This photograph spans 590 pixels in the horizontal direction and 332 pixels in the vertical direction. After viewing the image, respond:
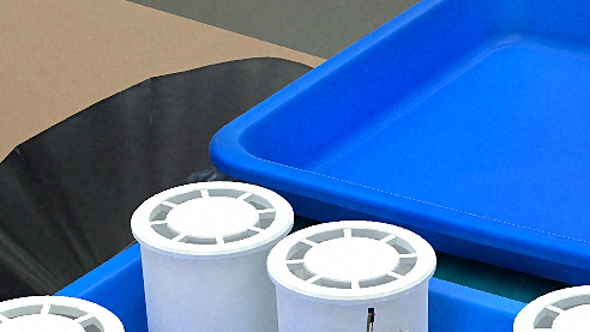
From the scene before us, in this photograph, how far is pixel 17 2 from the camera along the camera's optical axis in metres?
1.986

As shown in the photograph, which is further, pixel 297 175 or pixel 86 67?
pixel 86 67

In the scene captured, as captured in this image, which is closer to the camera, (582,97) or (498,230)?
(498,230)

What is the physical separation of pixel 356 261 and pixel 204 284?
55mm

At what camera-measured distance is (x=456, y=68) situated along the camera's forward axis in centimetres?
106.0

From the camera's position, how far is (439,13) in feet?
3.482

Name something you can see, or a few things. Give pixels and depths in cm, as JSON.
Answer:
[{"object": "white cylindrical component", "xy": [203, 325], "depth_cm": 79.4}]

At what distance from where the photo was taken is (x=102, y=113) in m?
1.076

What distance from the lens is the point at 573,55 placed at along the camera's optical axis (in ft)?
3.519

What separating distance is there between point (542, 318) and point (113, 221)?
0.373 m

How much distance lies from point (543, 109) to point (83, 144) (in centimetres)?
21.5

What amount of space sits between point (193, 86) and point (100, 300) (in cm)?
30.9

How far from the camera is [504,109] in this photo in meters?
1.016

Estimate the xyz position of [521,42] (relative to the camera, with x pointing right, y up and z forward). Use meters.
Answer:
(0.108, 0.059, 1.088)

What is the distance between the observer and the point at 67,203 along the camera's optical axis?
1.050 metres

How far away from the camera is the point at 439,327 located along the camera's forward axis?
2.643ft

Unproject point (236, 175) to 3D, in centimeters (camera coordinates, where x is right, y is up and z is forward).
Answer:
(-2.3, -0.4, 91.1)

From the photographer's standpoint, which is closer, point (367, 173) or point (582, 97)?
point (367, 173)
